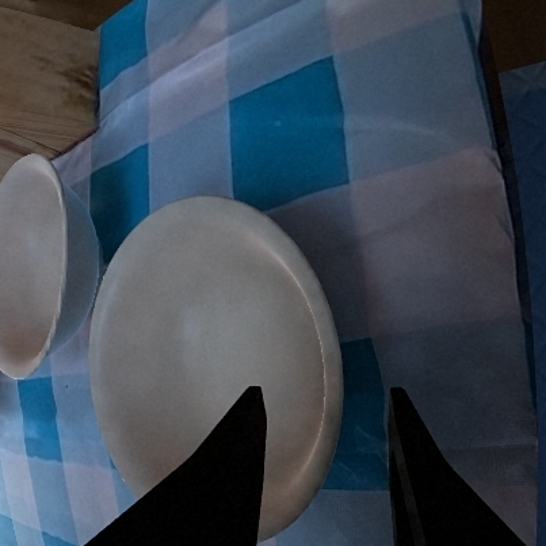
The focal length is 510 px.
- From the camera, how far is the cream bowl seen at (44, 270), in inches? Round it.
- I'd estimate 11 inches.
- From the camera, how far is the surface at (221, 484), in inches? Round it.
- I'd estimate 3 inches.
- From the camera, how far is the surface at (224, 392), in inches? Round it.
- I'd estimate 8 inches.
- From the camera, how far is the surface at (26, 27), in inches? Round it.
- I'd estimate 10 inches.
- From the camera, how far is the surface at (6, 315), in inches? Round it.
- I'd estimate 11 inches.
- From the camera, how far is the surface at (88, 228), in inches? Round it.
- I'd estimate 9 inches.
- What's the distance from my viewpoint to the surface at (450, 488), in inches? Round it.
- 3 inches.
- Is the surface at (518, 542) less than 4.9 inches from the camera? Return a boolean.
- True
